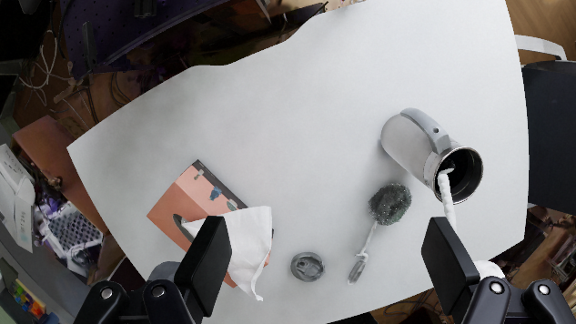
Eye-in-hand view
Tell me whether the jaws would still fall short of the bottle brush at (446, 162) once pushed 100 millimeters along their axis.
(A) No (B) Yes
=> (B)
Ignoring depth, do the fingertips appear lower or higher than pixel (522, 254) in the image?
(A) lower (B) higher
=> (B)
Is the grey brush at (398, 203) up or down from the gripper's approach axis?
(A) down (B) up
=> (A)
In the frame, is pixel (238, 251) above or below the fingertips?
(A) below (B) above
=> (A)
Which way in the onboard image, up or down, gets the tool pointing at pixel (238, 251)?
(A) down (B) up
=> (A)
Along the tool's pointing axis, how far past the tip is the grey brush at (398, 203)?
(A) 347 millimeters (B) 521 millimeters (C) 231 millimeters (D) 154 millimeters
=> (A)
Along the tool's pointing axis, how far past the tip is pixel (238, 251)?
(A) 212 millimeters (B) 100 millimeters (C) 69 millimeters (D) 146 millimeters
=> (A)
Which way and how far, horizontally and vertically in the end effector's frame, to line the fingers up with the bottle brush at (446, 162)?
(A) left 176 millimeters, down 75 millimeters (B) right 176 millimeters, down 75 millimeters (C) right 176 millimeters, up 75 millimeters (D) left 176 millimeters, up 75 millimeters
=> (B)
